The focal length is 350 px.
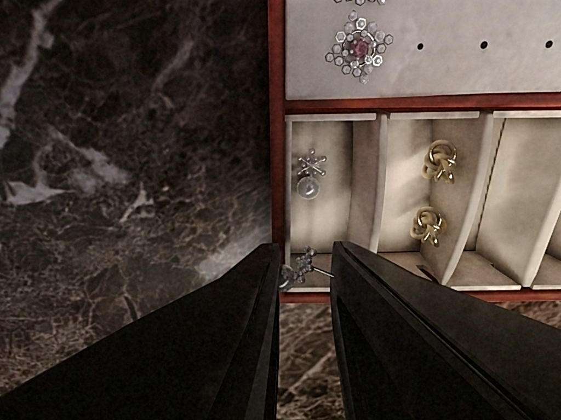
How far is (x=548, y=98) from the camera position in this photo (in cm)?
8.3

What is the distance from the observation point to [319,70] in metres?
0.080

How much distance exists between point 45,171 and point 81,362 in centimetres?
10.9

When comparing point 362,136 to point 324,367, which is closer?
point 362,136

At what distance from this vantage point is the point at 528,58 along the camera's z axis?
0.263 feet

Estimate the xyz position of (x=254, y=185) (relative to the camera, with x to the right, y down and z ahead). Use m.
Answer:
(-0.009, -0.008, 0.120)

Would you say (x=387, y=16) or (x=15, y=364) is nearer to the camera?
(x=387, y=16)

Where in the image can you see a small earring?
[430,162]

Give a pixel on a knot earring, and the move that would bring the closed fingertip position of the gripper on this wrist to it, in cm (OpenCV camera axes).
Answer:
(421, 221), offset (3.7, -1.2, 1.4)

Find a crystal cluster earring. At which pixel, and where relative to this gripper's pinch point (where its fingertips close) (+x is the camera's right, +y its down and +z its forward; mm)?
(360,49), offset (11, -50, -19)

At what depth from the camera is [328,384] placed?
0.537 feet

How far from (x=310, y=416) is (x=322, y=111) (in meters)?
0.152

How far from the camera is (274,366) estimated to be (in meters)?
0.074

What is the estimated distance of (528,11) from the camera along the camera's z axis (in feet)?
0.249

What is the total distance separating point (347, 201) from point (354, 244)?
3.3 cm

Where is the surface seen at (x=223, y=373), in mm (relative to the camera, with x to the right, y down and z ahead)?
(-5, 14, 29)

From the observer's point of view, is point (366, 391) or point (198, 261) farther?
point (198, 261)

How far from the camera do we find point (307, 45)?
78 mm

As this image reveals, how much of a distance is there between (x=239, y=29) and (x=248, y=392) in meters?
0.096

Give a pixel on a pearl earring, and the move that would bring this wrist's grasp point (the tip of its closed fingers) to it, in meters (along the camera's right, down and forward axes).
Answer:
(290, 278), offset (-0.004, 0.002, -0.005)

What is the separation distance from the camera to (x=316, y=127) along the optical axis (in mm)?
106
